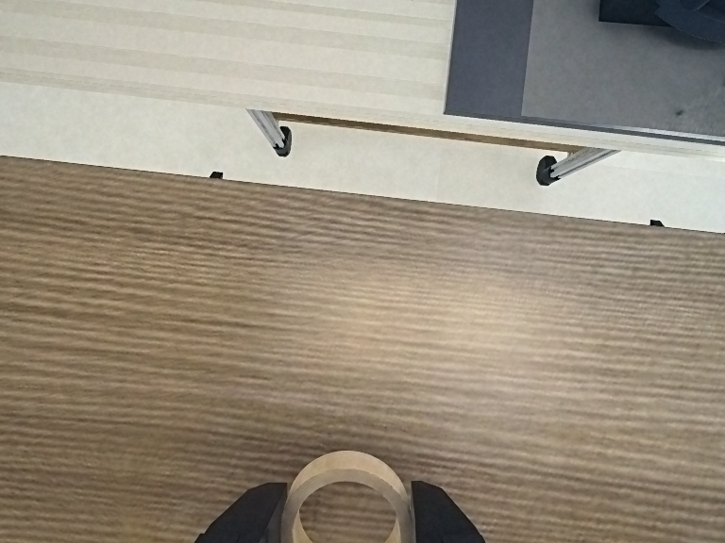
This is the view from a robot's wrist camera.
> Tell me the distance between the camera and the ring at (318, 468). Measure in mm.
approx. 158 millimetres
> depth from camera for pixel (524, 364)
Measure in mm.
approx. 208 millimetres
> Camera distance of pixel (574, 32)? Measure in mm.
approx. 196 millimetres
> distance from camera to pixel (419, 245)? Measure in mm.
approx. 208 millimetres
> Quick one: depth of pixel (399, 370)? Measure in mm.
approx. 208 millimetres
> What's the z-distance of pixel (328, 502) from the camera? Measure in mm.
approx. 208 millimetres
